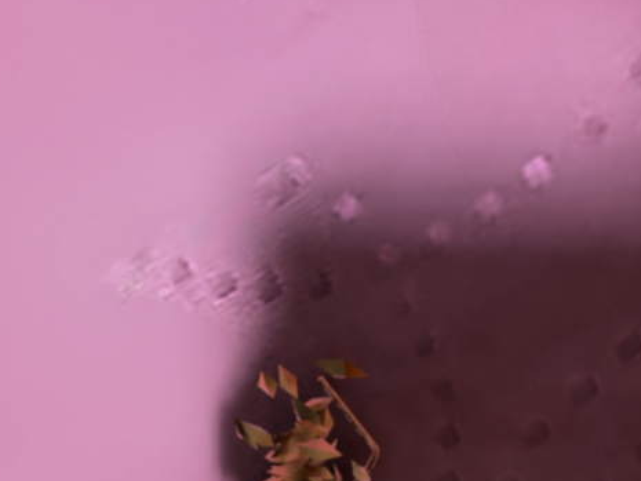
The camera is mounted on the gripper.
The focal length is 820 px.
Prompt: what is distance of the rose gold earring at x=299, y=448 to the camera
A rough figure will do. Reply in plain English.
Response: I'd estimate 0.12 m.

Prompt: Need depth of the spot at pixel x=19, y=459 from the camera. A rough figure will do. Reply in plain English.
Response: Its depth is about 0.13 m.

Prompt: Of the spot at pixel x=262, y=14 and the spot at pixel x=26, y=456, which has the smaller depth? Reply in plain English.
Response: The spot at pixel x=262, y=14, I think.

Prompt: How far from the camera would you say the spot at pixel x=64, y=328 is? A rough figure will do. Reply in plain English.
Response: That's 0.12 m.

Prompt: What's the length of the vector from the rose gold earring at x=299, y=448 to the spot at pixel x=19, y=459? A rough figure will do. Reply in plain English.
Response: Around 0.05 m.

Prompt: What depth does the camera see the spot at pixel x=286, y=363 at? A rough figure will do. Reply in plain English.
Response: It's roughly 0.12 m from the lens.

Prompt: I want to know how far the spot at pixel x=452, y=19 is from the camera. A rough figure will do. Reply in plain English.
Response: The camera is 0.11 m from the spot at pixel x=452, y=19.

